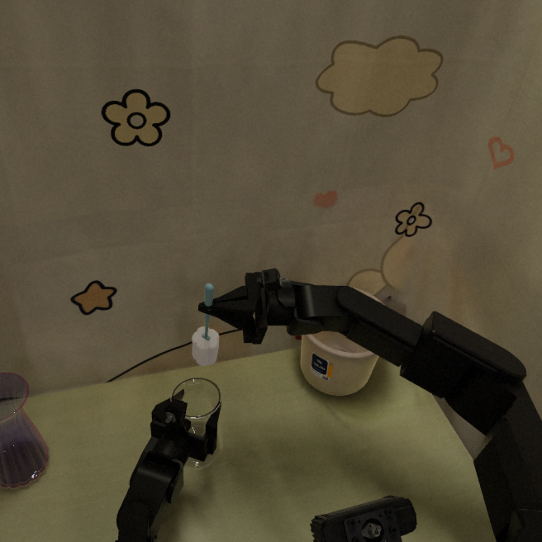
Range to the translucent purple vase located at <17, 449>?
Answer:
Somewhere near 987 millimetres.
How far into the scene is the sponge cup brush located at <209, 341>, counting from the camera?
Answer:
956 millimetres or so.
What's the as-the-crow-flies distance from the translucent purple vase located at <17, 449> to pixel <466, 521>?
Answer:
Estimated: 850 millimetres.
